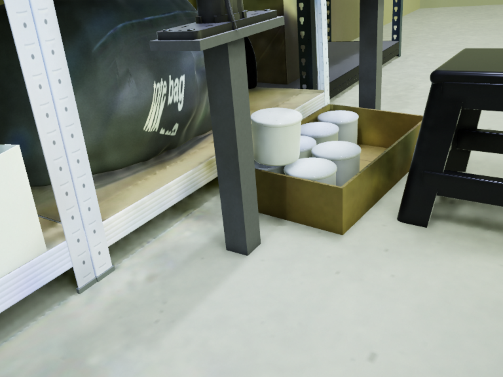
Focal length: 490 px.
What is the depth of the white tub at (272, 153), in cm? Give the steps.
True span ≈ 7.2 cm
Edges: (276, 127), (276, 166)
Apparent span = 166 − 127 = 39 px
Depth = focal length × true span ÷ apparent span = 490 × 7.2 ÷ 39 = 90.5 cm
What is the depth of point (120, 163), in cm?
94.5
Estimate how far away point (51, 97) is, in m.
0.645
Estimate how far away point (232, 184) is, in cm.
74.0
